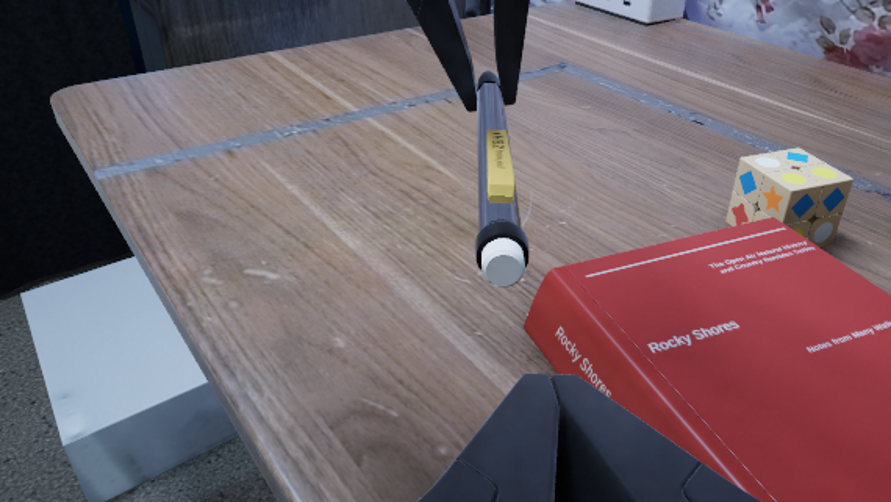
Q1. Horizontal and vertical move so the jaws point at the mechanical pencil located at (510,246)? Roughly is fine. Say it as you would aloud.
A1. left by zero centimetres / up by two centimetres

Q2. How far in front of the tool tip does the mechanical pencil located at (510,246) sit along the approach axis, ignoring sideways offset? Roughly is fine. Say it as you would aloud.
A2. two centimetres

Q3. Right or left: which way to slide the gripper toward the surface at (643,238)?
A3. right

Q4. To get my fingers lined up with the surface at (857,352), which way and how far do I move sideways? Roughly is fine. Say it as you would aloud.
A4. right by sixteen centimetres

